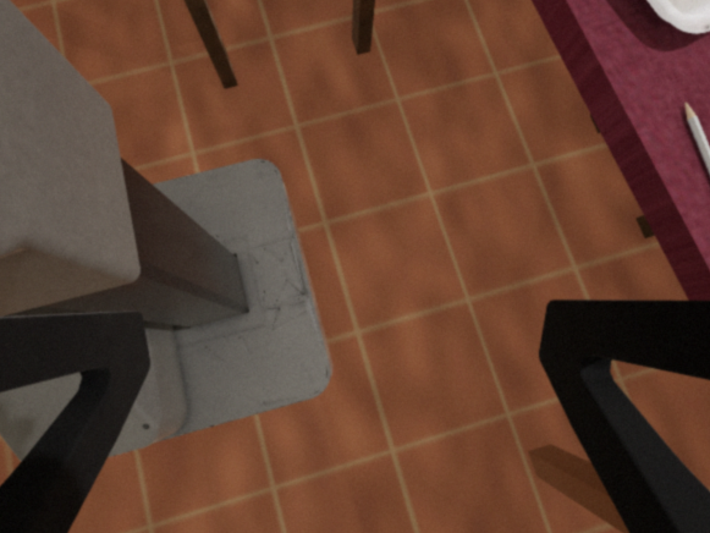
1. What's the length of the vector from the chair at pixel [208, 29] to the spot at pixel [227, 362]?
Approx. 78 cm.
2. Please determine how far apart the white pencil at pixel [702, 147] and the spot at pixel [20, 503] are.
Approx. 43 cm.
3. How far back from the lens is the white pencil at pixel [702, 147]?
Approx. 32 cm.
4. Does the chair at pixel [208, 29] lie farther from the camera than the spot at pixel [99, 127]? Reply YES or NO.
YES.
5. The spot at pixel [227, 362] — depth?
Approx. 73 cm.
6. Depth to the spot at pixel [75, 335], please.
Approx. 6 cm.
